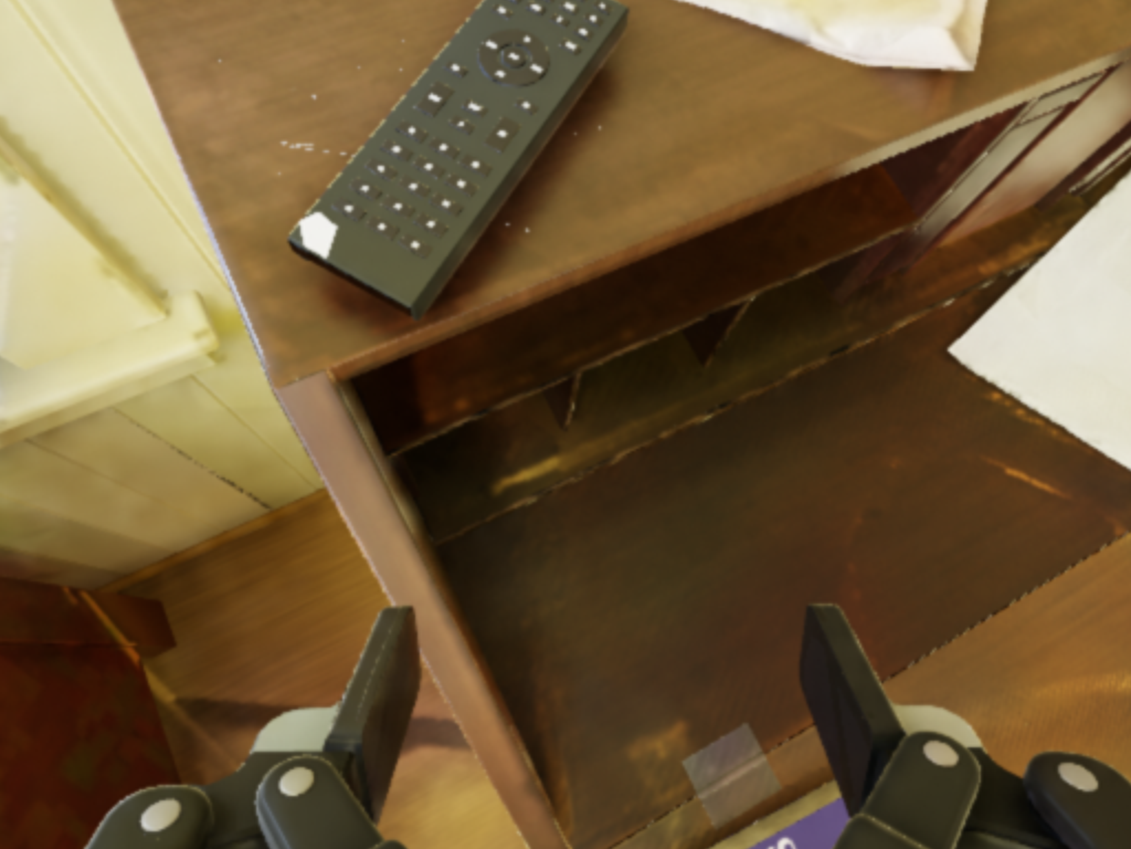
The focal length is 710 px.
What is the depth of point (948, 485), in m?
0.53
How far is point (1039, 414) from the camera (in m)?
0.56
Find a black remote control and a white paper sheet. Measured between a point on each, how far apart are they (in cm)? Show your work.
Black remote control: pixel (427, 197), depth: about 25.2 cm
White paper sheet: pixel (1083, 306), depth: about 58.4 cm
Offset in the image plane: about 46.5 cm
Depth offset = 58.4 - 25.2 = 33.2 cm
Distance = sqrt(offset in the image plane^2 + depth offset^2) = sqrt(46.5^2 + 33.2^2) = 57.1 cm
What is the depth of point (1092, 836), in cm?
9.7
